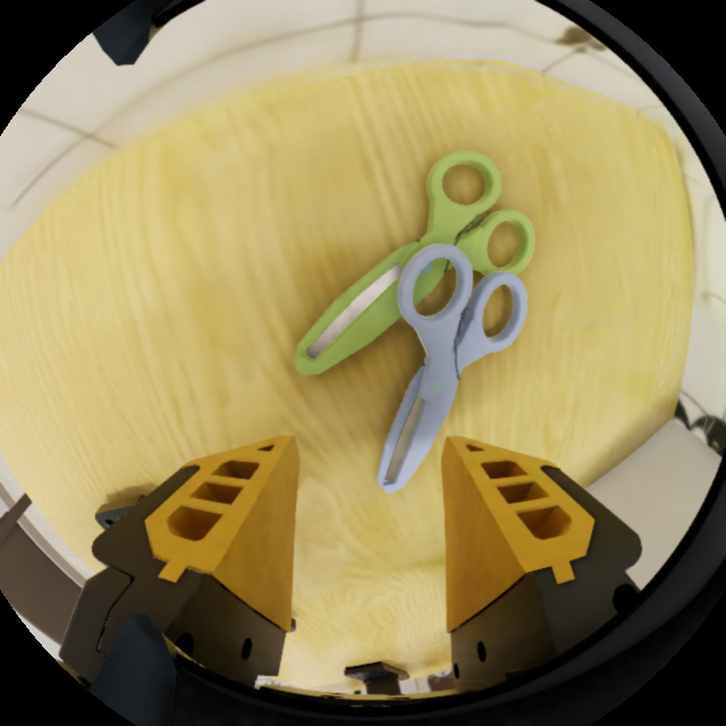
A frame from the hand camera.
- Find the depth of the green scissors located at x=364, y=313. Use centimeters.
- 11.9 centimeters
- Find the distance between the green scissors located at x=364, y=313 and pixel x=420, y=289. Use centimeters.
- 2.5 centimeters
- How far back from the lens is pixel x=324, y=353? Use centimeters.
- 12.3 centimeters
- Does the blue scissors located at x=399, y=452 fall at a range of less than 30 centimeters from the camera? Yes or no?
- yes
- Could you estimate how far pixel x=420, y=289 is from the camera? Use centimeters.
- 11.9 centimeters
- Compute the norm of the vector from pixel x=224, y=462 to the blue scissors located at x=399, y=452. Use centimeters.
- 9.5 centimeters
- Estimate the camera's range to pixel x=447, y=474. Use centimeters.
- 8.8 centimeters
